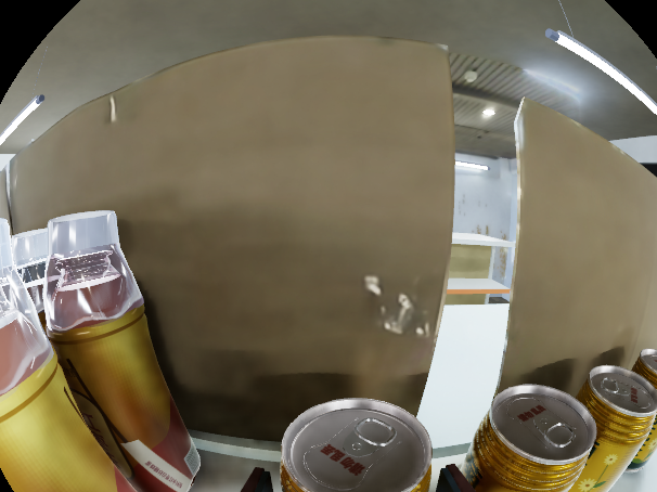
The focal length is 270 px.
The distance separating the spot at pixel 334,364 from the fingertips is 6.7 centimetres.
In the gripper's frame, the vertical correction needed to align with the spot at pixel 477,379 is 1.4 centimetres down.
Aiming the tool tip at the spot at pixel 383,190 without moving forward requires 1.3 centimetres right and 13.8 centimetres up.
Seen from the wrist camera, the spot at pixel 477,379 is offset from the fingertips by 14.4 centimetres right.
